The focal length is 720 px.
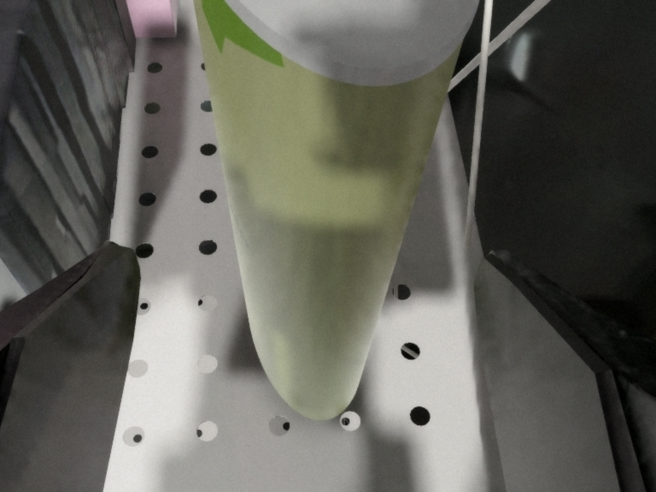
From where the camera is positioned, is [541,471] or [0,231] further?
[0,231]

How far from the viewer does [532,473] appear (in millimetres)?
114

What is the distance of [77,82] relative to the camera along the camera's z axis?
25.9cm

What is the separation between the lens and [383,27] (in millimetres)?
98

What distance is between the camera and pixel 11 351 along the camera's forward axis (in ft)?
0.299

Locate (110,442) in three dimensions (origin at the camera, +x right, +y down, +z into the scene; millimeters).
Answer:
(-39, 35, 130)

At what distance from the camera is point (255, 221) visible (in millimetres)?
163

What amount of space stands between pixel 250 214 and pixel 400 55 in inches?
2.94

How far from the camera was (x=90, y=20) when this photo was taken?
28.3 centimetres

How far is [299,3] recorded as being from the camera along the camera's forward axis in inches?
3.93

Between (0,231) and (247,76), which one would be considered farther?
(0,231)

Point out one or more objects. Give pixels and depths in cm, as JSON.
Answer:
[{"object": "green bottle", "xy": [328, 187], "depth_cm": 12.6}]

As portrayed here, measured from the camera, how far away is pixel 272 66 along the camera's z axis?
0.355 ft

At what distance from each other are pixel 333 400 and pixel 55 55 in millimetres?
145

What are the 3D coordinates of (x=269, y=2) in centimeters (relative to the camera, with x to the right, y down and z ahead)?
(-0.8, -3.4, 10.1)

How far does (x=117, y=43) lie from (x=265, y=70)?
239mm

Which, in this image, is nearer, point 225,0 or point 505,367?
point 225,0

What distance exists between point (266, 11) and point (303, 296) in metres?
0.084
